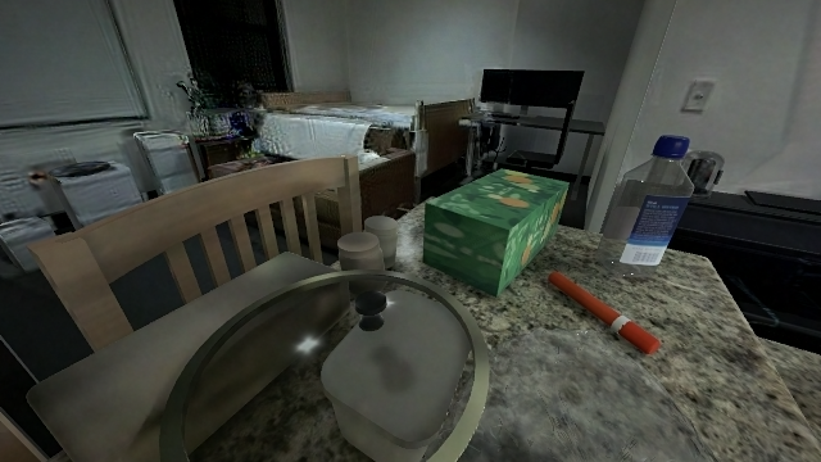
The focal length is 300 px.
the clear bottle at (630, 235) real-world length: 15.7 cm
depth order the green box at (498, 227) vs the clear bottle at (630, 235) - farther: The clear bottle
